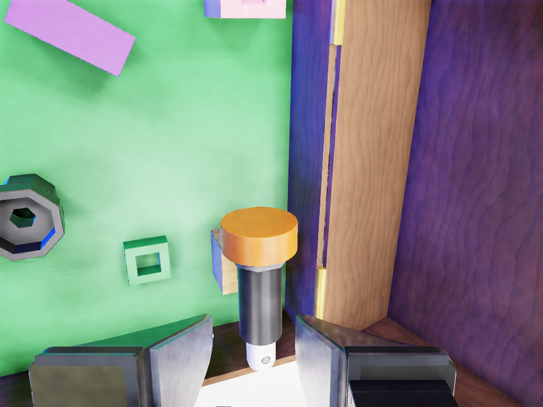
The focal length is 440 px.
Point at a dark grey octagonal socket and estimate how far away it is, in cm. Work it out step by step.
Location: (24, 231)
Endpoints: (32, 173), (32, 258)
Size in pixels = 258 - 173 = 85 px
Real size ≈ 3.5 cm
Depth = focal length · real size / size in pixels = 440 · 3.5 / 85 = 18.1 cm
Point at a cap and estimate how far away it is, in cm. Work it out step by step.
Location: (276, 238)
Endpoints: (220, 236), (297, 236)
Size in pixels = 297 - 220 = 77 px
Real size ≈ 3.2 cm
Depth = focal length · real size / size in pixels = 440 · 3.2 / 77 = 18.3 cm
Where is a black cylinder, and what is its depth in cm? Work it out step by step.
Location: (252, 284)
Endpoints: (239, 316), (282, 315)
Size in pixels = √((282 - 239)² + (316 - 315)²) = 43 px
Real size ≈ 1.9 cm
Depth = focal length · real size / size in pixels = 440 · 1.9 / 43 = 19.4 cm
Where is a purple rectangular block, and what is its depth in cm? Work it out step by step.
Location: (44, 21)
Endpoints: (60, 49), (80, 7)
Size in pixels = √((80 - 60)² + (49 - 7)²) = 47 px
Real size ≈ 1.5 cm
Depth = focal length · real size / size in pixels = 440 · 1.5 / 47 = 14.0 cm
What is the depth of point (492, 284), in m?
0.20
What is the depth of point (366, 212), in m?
0.21
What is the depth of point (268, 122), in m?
0.21
